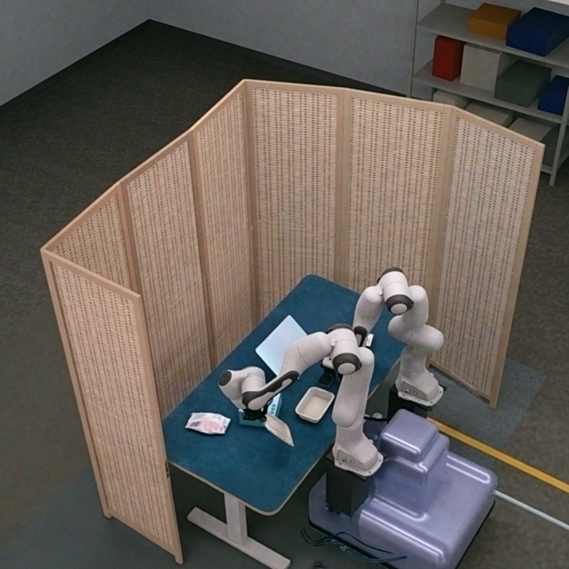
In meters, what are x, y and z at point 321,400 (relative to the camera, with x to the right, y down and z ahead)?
(0.171, 0.539, 4.368)

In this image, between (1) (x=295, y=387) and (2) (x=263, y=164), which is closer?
(1) (x=295, y=387)

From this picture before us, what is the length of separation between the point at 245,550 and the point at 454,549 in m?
1.03

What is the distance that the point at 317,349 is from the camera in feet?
11.85

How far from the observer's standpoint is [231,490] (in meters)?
4.00

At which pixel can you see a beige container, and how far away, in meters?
(312, 403), 4.357 meters

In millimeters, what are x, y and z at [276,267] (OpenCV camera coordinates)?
(-43, -97, 5381)

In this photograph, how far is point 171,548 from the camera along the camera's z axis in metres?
4.53

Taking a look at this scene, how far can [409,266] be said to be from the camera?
5106 millimetres

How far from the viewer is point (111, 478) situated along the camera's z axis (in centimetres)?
449.2

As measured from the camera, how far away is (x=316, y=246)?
5.23 m

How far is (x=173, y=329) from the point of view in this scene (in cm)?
478.4

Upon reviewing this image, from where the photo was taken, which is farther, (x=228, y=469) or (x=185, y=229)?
(x=185, y=229)

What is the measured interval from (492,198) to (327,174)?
88.1 centimetres

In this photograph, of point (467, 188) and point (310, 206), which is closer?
point (467, 188)

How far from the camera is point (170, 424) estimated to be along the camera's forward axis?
4279mm

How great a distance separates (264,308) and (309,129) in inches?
50.71

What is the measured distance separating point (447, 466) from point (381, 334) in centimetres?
71.4
